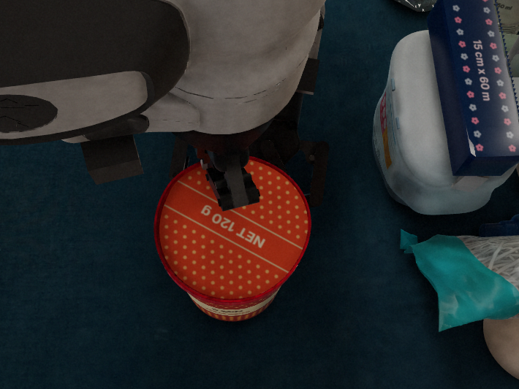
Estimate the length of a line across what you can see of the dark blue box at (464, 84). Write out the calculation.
Physical size ~ 5.7 cm
Edge pixels: (438, 89), (508, 77)
Size in the image = sqrt((508 - 438)**2 + (89 - 77)**2) = 71 px
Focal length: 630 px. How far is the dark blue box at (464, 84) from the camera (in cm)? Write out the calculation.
Distance = focal length * physical size / size in the image = 630 * 5.7 / 71 = 50.6 cm
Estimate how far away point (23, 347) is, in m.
0.570
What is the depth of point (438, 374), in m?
0.597
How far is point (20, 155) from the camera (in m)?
0.628
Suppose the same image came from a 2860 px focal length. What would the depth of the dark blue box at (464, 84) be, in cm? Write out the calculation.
Distance = focal length * physical size / size in the image = 2860 * 5.7 / 71 = 229.6 cm
